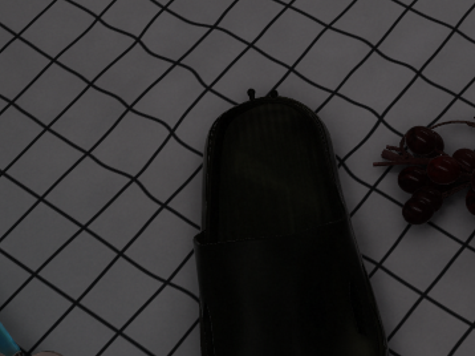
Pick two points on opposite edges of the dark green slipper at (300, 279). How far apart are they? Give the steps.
True size ≈ 11.0 cm
Edges: (199, 292), (367, 271)
Apparent size = sqrt((367 - 199)^2 + (292 - 271)^2) = 169 px
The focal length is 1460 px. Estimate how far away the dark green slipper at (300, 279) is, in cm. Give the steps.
Depth = focal length * true size / apparent size = 1460 * 11.0 / 169 = 95.0 cm
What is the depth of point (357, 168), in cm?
101.5
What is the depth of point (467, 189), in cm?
100.0
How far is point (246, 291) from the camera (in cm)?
89.9
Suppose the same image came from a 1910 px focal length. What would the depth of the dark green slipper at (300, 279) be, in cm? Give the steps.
Depth = focal length * true size / apparent size = 1910 * 11.0 / 169 = 124.3 cm
